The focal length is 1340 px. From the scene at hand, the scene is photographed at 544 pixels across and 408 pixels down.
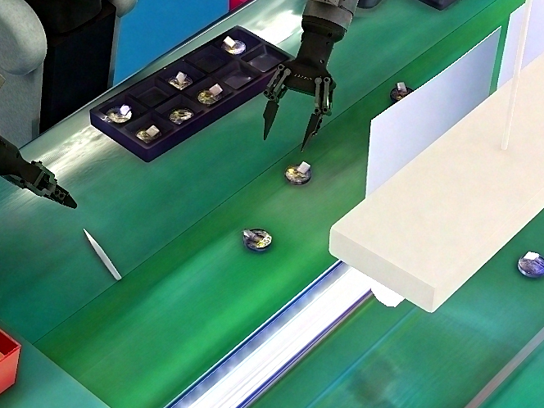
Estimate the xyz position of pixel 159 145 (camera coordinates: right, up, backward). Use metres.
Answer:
(-0.179, 0.093, -2.114)

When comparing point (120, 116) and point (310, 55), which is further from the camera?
point (120, 116)

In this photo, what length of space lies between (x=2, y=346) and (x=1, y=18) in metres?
0.727

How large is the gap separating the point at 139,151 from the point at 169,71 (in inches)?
8.06

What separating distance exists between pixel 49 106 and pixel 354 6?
1.951 feet

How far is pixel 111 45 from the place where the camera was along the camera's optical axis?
235.5cm

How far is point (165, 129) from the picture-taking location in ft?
7.091

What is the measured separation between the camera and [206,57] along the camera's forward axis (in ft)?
7.574

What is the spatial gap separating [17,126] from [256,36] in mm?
455

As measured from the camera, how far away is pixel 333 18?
203.0 cm

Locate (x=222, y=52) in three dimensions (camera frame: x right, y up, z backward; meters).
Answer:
(-0.085, 0.260, -2.294)

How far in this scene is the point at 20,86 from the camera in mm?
2288

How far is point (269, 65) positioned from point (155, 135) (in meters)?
0.272

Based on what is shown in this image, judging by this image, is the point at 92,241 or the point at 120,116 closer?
the point at 92,241

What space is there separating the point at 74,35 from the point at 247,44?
0.307 metres

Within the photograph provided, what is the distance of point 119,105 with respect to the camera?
2.203m

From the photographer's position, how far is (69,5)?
86.39 inches

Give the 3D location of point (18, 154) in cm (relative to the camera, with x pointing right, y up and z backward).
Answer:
(-34.8, 6.8, -182.5)

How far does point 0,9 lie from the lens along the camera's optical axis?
214.9cm

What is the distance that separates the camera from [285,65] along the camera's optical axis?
6.757 feet
